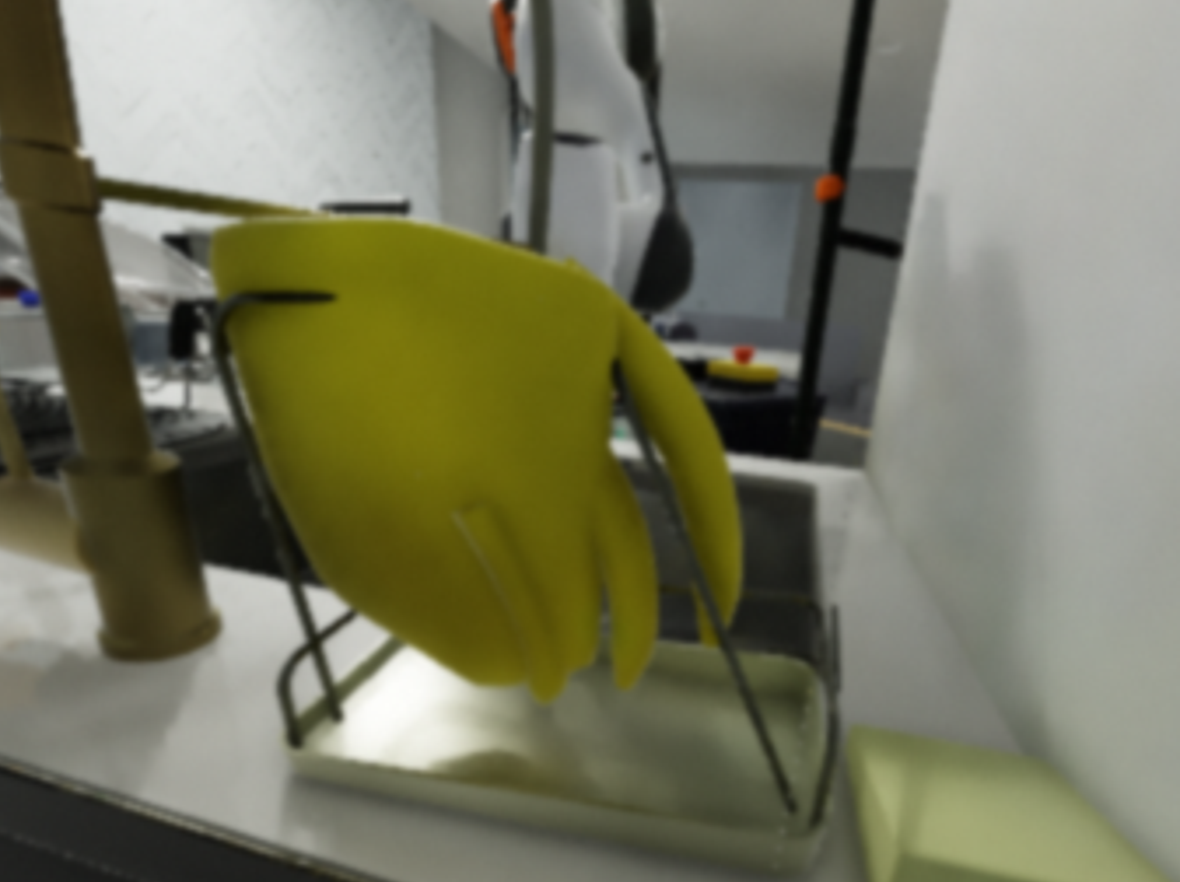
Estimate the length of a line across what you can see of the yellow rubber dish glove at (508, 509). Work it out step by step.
Real size ~ 16.3 cm
Edges: (426, 221), (561, 692)
Size in the image = sqrt((561 - 426)**2 + (692 - 221)**2) = 490 px
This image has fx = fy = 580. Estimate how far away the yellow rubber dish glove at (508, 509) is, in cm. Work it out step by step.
Distance = focal length * real size / size in the image = 580 * 16.3 / 490 = 19.3 cm
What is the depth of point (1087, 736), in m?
0.21
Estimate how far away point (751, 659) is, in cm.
27.3
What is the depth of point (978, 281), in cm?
37.8
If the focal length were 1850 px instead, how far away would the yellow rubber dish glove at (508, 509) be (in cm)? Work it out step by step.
Distance = focal length * real size / size in the image = 1850 * 16.3 / 490 = 61.5 cm
